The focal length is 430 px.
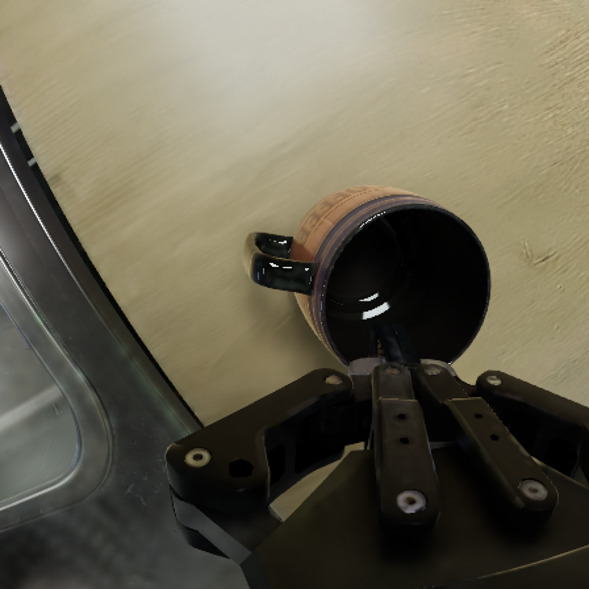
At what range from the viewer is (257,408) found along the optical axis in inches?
4.11

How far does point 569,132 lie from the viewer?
10.96 inches

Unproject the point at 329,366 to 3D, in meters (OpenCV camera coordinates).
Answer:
(0.026, 0.053, 0.314)

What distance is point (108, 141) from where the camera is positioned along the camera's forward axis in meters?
0.246

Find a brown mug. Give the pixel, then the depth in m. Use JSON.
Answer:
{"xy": [387, 253], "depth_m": 0.285}

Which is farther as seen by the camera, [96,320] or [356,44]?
[96,320]

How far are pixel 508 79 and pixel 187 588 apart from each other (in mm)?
576

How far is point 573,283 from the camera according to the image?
32.2 cm

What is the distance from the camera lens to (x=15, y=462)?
40.8 cm

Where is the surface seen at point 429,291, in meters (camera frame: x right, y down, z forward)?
(0.085, -0.002, 0.262)

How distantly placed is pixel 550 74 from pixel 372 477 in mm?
329

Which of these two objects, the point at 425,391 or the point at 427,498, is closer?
the point at 427,498

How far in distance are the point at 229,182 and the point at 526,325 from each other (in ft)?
0.870

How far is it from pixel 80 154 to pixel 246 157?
0.110m

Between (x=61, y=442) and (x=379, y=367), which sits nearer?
(x=379, y=367)

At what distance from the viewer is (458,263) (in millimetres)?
228

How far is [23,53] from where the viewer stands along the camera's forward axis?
217 millimetres

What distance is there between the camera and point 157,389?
313 millimetres
